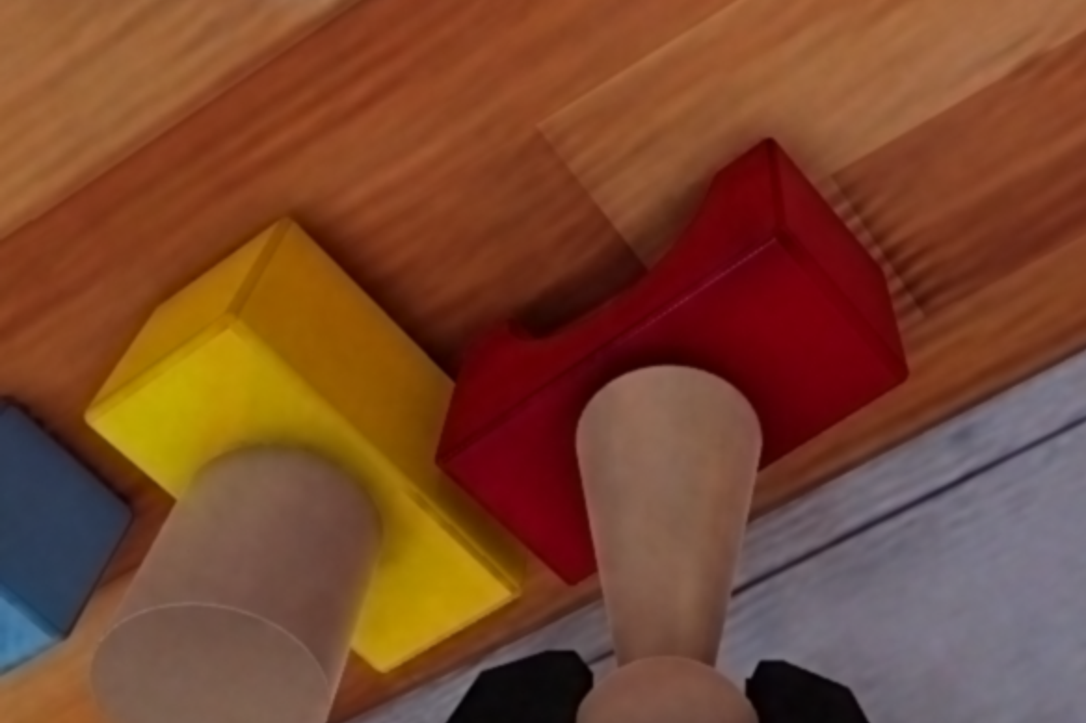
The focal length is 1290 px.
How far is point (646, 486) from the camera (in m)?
0.148
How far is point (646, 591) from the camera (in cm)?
13.7
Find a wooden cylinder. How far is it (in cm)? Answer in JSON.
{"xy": [227, 658], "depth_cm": 15.3}
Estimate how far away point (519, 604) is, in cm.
23.0
